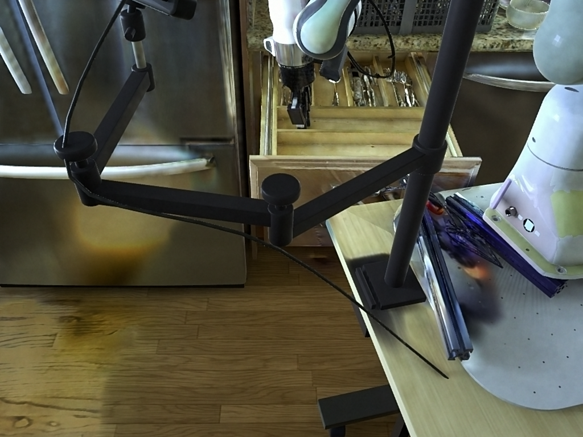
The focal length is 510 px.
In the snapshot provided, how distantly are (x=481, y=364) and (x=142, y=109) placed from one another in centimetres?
96.9

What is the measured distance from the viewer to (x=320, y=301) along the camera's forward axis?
1.824 metres

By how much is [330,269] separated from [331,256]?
0.067 meters

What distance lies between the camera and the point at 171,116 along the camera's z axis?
1.284 m

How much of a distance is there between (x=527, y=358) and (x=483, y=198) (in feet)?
1.183

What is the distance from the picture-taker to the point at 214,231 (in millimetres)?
1585

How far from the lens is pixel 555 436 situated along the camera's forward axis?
0.671 metres

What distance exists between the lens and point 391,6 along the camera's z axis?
4.249 ft

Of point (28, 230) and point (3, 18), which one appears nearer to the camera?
point (3, 18)

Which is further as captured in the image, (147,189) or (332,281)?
(332,281)

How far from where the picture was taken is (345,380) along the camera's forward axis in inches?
63.30

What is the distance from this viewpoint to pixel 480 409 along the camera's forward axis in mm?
696

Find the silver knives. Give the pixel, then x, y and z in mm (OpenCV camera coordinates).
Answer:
[358,96], at (170, -309, 1278)

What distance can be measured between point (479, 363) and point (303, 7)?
705 mm

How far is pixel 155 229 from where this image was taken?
1.568 m

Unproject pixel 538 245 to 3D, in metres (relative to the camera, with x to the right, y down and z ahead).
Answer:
(0.402, 0.044, 0.824)

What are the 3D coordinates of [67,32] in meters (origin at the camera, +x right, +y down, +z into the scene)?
(-0.498, -0.413, 1.123)

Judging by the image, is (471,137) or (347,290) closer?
(471,137)
